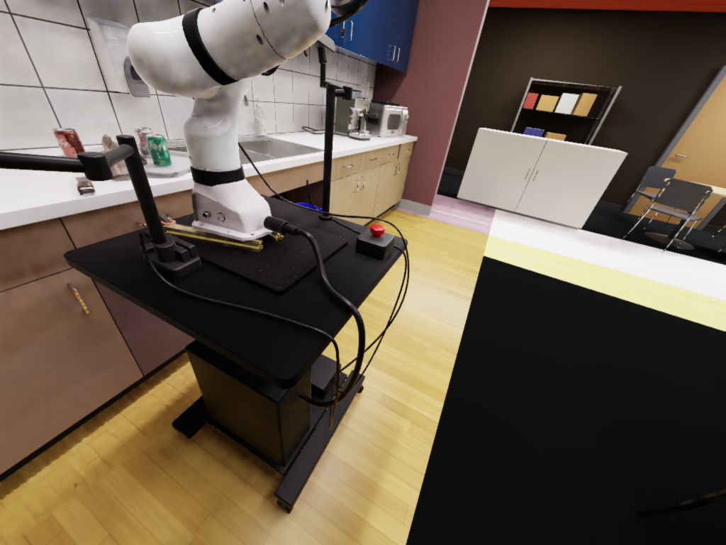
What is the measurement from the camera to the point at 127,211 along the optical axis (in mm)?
856

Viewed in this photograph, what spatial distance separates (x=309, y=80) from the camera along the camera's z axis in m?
2.154

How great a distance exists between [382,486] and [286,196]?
187.6 cm

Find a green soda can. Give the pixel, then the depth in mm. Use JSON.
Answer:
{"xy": [159, 147], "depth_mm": 965}

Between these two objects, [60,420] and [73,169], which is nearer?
[73,169]

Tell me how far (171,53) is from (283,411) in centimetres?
81.0

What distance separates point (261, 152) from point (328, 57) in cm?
116.9

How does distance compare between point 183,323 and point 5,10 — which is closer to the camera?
point 183,323

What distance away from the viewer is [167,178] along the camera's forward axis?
0.934m

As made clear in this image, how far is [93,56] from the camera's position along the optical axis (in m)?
1.077

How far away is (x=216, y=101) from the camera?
59.0 centimetres

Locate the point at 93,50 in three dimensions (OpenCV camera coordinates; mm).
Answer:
(-1081, -888, 1072)

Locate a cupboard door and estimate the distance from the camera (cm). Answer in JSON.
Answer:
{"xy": [381, 25], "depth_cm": 213.7}

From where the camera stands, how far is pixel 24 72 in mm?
945

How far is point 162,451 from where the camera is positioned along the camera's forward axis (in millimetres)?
993

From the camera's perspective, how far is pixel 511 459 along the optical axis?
111.9 centimetres

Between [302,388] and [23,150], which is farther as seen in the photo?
[23,150]

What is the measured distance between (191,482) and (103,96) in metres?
1.581

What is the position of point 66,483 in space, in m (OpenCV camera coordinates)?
(-0.984, 0.700, 0.887)
